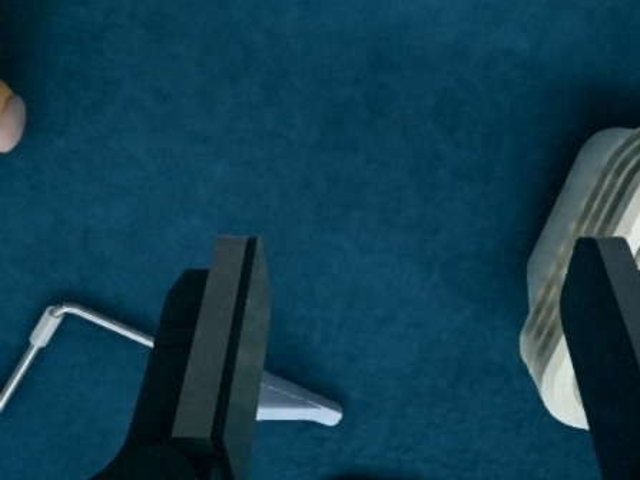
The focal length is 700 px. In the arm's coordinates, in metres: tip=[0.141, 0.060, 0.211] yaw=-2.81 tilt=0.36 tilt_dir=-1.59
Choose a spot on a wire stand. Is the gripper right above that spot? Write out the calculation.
Wire stand: at (291, 397)
Spot straight below the gripper: (332, 53)
Offset right in the image ≈ -0.024 m
Offset up in the image ≈ -0.161 m
Image right, in the arm's axes = (cos(yaw), sin(yaw)) = (cos(-2.81), sin(-2.81)) = (-0.946, -0.326)
Image up, in the arm's axes = (-sin(yaw), cos(yaw)) = (0.326, -0.946)
Move = offset right × image right + offset up × image up = -0.024 × (-0.946, -0.326) + (-0.161) × (0.326, -0.946) = (-0.030, 0.160) m
Goal = tip + move = (0.141, 0.060) + (-0.030, 0.160) = (0.111, 0.220) m
Distance to move = √((-0.030)² + 0.160²) = 0.163 m
Lined up (within 0.02 m)? 0.163 ≥ 0.02, so no
